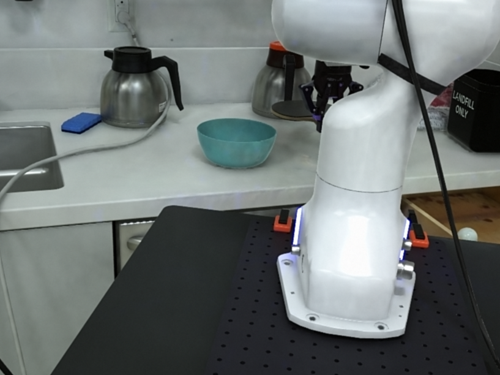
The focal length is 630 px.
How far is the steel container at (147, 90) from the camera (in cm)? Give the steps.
Physical span ≈ 19.3 cm
Edge pixels: (101, 88), (181, 92)
Apparent span = √((181 − 101)² + (92 − 88)²) = 80 px
Depth = focal length × physical span / apparent span = 630 × 19.3 / 80 = 152.0 cm
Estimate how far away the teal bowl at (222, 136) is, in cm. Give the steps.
Physical span ≈ 15.5 cm
Edge pixels: (199, 143), (274, 143)
Apparent span = 274 − 199 = 75 px
Depth = focal length × physical span / apparent span = 630 × 15.5 / 75 = 130.2 cm
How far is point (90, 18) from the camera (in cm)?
158.8
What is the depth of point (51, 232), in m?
1.134
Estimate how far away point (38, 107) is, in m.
1.628
